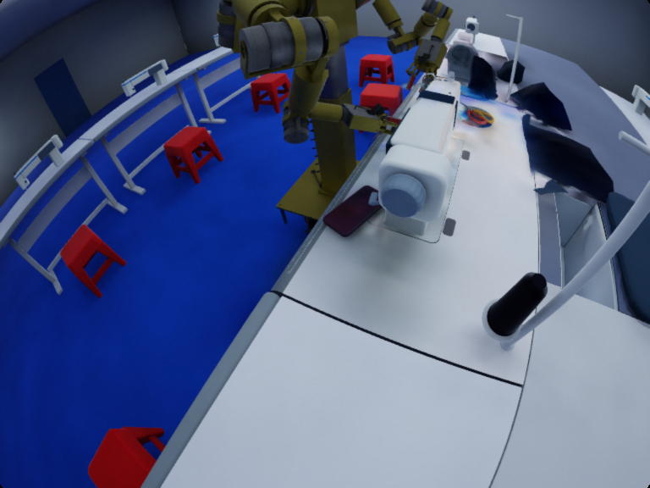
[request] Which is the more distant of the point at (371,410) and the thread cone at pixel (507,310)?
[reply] the point at (371,410)
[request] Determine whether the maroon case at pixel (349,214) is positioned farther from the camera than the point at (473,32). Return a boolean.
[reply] false
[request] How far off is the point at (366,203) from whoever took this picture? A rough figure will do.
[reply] 26 inches
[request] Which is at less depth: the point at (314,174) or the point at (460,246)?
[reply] the point at (460,246)
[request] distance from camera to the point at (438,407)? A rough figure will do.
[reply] 15 inches
